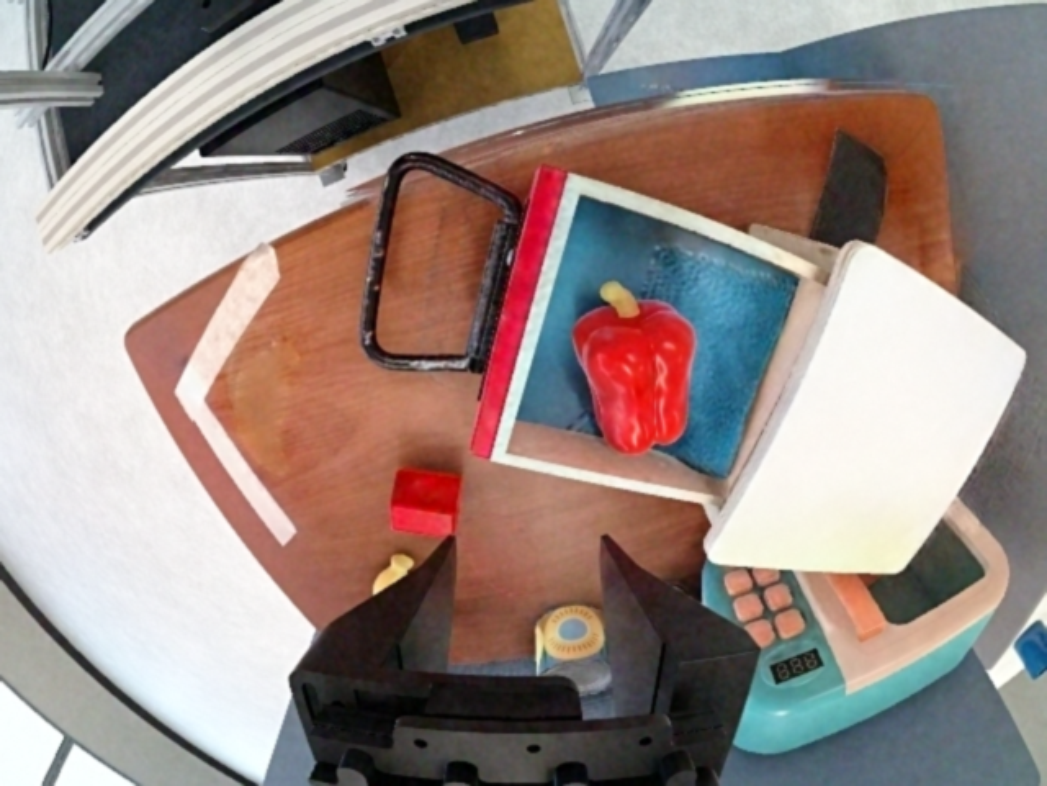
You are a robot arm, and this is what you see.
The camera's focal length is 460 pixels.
width of the red pepper? (in cm) Reply in plain English. About 4.3 cm.
Width across the red block, please. (in cm) Reply in plain English. Looks like 4.0 cm.
